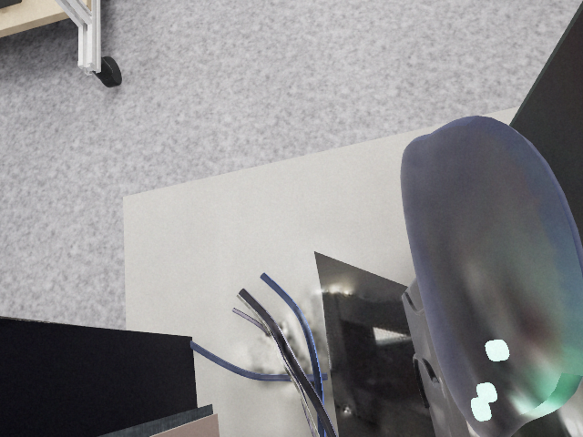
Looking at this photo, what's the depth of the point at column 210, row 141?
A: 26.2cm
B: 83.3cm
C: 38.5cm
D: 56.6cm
D
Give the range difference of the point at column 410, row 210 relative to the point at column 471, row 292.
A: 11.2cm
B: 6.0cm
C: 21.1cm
B
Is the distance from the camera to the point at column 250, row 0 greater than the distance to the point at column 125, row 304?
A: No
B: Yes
B
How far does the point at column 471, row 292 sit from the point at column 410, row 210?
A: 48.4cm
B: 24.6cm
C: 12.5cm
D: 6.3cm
D
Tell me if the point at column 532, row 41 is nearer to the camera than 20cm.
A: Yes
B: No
B
